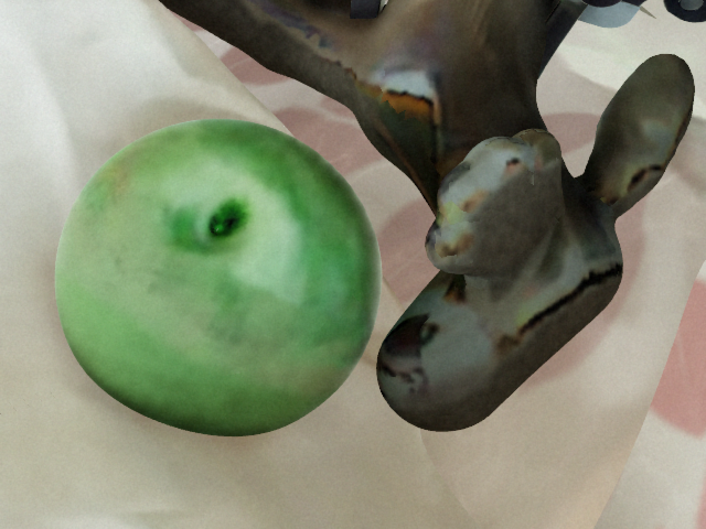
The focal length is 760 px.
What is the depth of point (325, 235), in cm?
16.8
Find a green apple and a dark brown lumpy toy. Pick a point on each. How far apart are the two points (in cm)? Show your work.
Green apple: pixel (220, 263), depth ≈ 16.0 cm
Dark brown lumpy toy: pixel (502, 176), depth ≈ 15.9 cm
Gap across the image ≈ 6.2 cm
Depth gap = 16.0 - 15.9 = 0.1 cm
Distance = sqrt(gap across the image^2 + depth gap^2) = sqrt(6.2^2 + 0.1^2) = 6.2 cm
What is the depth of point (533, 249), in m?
0.172
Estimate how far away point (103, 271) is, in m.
0.160
